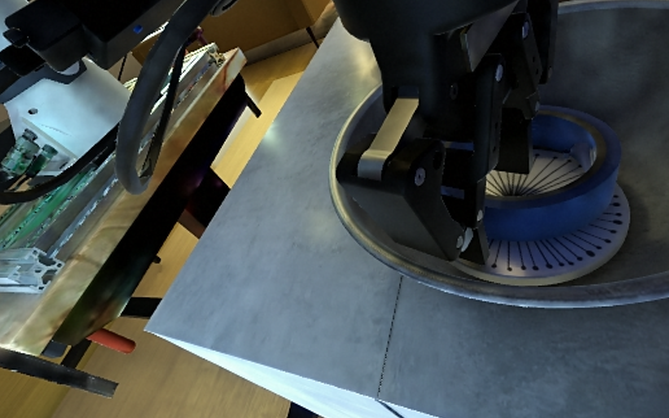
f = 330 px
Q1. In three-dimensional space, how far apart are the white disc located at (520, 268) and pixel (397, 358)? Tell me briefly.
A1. Somewhere around 8.1 cm.

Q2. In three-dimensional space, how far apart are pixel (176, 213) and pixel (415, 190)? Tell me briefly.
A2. Somewhere around 50.7 cm.

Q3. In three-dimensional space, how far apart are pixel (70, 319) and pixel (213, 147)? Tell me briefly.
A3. Somewhere around 33.8 cm.

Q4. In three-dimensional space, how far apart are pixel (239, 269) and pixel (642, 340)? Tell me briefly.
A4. Somewhere around 25.8 cm.

